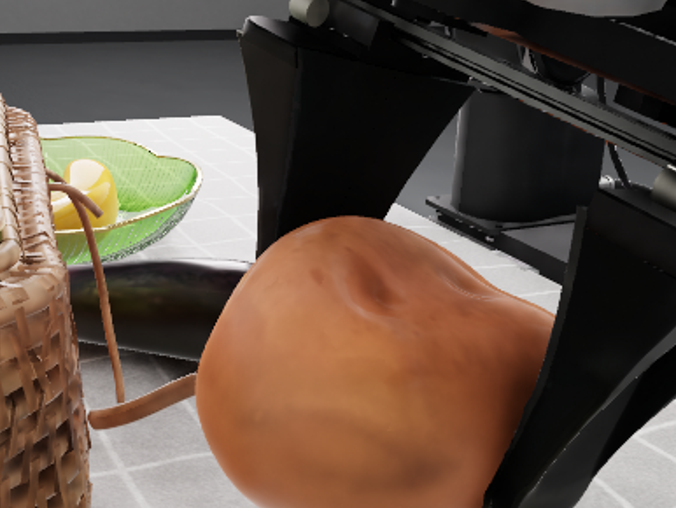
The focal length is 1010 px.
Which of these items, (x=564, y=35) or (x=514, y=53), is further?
(x=514, y=53)

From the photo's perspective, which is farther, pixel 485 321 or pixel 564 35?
pixel 485 321

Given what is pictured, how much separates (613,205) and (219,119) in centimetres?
85.1

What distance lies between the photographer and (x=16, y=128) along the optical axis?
0.352m

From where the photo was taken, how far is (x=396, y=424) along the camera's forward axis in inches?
6.54

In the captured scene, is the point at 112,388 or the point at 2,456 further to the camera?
the point at 112,388

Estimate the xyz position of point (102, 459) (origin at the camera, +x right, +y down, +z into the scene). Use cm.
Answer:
(-8.6, 7.6, 36.4)

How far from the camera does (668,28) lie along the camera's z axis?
0.153 metres

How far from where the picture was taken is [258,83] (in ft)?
0.677

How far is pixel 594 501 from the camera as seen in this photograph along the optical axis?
0.356 metres

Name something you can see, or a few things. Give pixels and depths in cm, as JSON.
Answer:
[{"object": "brown potato", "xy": [396, 347], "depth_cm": 17.1}]

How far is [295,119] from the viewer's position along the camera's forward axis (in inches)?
7.92

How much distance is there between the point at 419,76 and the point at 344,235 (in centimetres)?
4.5

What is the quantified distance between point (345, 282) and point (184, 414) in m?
0.237

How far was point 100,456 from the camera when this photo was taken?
366 mm

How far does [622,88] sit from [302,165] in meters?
0.068

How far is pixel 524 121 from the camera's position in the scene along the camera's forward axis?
2.101 ft

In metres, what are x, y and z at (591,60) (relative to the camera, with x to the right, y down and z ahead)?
(0.038, -0.029, 0.155)
